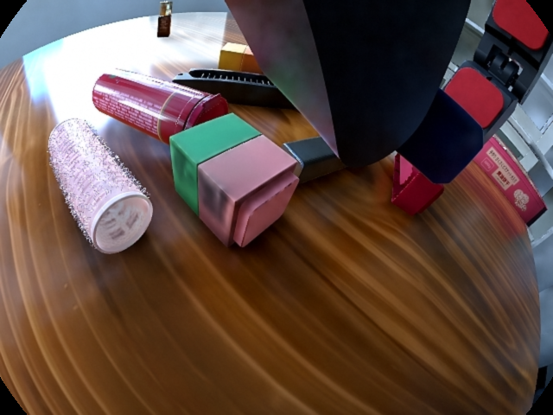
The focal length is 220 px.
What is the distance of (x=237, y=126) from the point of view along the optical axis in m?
0.086

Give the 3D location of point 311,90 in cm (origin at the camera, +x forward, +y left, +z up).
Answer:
(3.0, -0.5, 1.7)

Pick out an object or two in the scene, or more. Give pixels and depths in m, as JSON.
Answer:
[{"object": "pink hair roller", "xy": [73, 144], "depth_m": 0.063}, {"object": "pink tin box", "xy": [527, 200], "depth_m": 0.231}, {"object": "green brick", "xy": [230, 136], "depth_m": 0.081}, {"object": "brown bottle", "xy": [165, 28], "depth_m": 0.232}, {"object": "red candy tube", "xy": [119, 98], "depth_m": 0.091}]

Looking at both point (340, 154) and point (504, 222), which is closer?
point (340, 154)

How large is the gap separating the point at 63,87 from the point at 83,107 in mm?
75

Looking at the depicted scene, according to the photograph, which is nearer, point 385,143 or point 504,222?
point 385,143

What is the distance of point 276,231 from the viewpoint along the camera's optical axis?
0.329ft

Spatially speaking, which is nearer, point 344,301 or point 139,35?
point 344,301

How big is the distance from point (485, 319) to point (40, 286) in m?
0.262

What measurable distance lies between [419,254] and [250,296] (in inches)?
4.10

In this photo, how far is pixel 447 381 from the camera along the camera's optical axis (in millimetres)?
69

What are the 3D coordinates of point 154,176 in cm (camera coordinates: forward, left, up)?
(10.0, 6.1, 1.5)

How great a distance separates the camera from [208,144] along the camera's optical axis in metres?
0.075

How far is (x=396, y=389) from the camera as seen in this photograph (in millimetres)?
66

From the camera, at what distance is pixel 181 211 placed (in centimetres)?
9.3

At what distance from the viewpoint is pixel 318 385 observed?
0.064 meters

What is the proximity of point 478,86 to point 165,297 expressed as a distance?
7.16 inches

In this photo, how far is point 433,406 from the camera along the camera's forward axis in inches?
2.36
